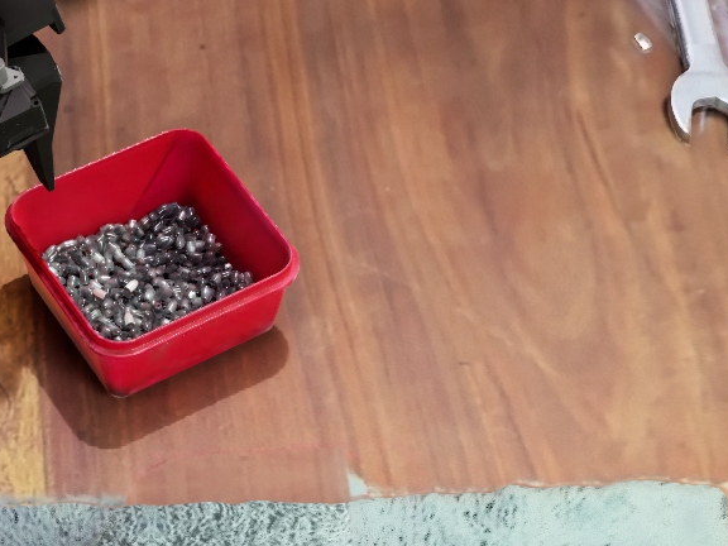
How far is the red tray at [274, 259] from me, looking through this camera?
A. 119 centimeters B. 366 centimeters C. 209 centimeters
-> A
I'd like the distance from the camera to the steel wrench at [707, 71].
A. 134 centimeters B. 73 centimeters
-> A
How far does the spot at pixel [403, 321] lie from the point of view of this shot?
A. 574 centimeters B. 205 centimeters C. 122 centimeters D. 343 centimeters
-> C
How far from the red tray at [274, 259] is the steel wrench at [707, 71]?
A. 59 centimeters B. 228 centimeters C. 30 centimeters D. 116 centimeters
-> C
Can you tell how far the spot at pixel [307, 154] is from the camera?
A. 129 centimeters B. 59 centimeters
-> A
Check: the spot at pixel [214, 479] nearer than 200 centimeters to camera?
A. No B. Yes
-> B
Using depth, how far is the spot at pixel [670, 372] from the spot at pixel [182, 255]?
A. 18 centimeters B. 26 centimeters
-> B
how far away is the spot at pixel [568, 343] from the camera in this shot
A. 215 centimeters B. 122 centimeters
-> B
